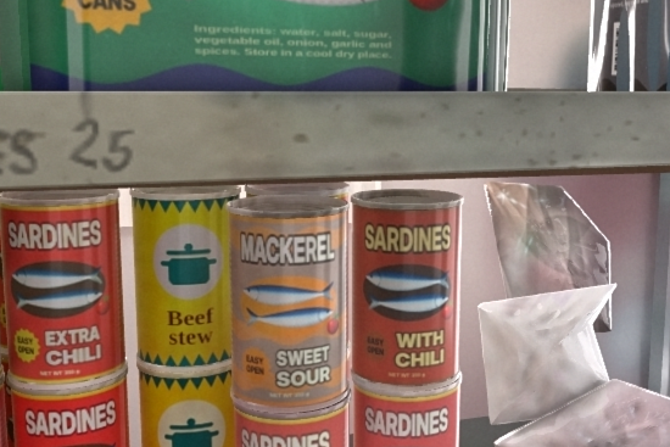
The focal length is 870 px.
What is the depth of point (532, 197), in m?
0.913
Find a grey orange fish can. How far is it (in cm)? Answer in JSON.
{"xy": [308, 370], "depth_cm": 37.2}
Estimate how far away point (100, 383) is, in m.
0.405
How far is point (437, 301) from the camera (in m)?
0.397
